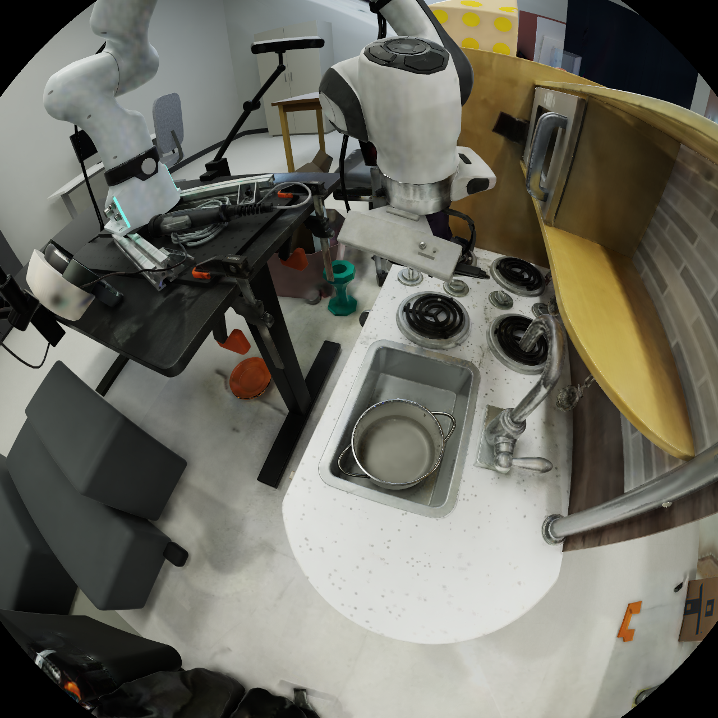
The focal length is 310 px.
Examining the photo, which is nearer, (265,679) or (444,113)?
(444,113)

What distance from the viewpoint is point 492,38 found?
307mm

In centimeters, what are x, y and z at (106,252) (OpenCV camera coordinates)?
(-58.1, -24.6, 50.7)

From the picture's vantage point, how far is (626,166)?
0.190 meters

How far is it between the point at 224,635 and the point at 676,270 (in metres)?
1.248

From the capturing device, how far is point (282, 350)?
757 millimetres

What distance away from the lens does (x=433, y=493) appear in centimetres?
41.7

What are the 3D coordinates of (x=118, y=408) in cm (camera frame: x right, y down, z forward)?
(-108.9, 22.5, 107.7)

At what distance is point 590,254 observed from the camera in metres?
0.259

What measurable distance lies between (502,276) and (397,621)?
0.644m

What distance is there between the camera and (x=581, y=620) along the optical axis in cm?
53.9

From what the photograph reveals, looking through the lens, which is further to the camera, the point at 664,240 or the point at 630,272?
the point at 630,272

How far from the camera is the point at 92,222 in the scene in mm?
711

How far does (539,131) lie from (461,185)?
0.392 ft

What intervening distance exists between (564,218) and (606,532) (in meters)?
0.361

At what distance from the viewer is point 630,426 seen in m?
0.224

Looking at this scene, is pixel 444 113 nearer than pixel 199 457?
Yes
